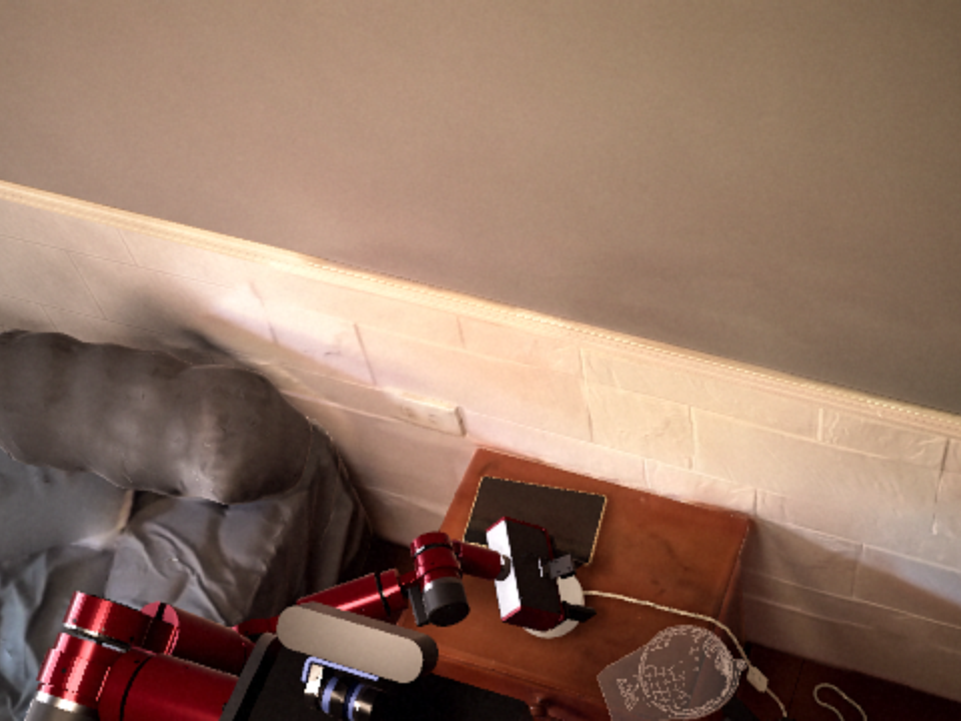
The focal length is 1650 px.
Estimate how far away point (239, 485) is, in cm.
251.9
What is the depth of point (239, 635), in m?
2.12
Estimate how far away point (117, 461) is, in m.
2.57
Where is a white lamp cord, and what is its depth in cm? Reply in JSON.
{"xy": [759, 675], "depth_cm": 256.6}
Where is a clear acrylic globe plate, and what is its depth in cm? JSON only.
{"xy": [659, 689], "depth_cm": 235.5}
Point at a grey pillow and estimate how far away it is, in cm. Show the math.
Pixel: (93, 417)
Edge pixels: (120, 486), (145, 348)
Apparent size = √((145 − 120)² + (486 − 348)²) = 140 px
True size ≈ 22.3 cm
Depth = focal length × true size ÷ apparent size = 1650 × 22.3 ÷ 140 = 262.8 cm
